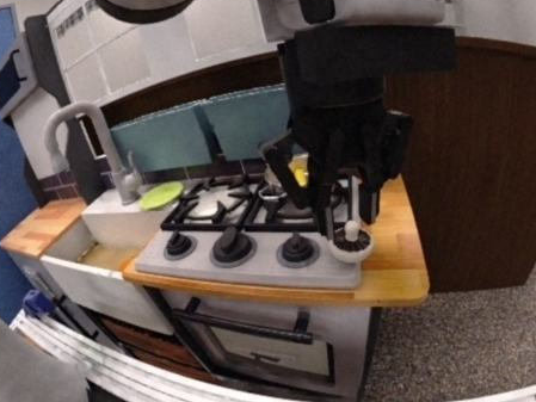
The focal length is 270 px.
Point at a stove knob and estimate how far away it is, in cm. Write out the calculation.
Position in the image: (225, 253)
Edge pixels: (217, 261), (244, 233)
Apparent size = √((244 − 217)² + (261 − 233)²) = 39 px
Actual size ≈ 4.6 cm
Distance = focal length × actual size ÷ apparent size = 270 × 4.6 ÷ 39 = 31.8 cm
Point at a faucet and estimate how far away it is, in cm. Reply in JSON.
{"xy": [108, 144], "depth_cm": 47.8}
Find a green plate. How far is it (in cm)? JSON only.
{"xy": [159, 197], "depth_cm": 52.1}
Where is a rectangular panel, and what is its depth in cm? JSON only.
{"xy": [4, 84], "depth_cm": 45.0}
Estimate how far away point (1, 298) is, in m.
0.580
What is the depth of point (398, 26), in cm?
9.9
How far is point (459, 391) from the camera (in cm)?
47.8
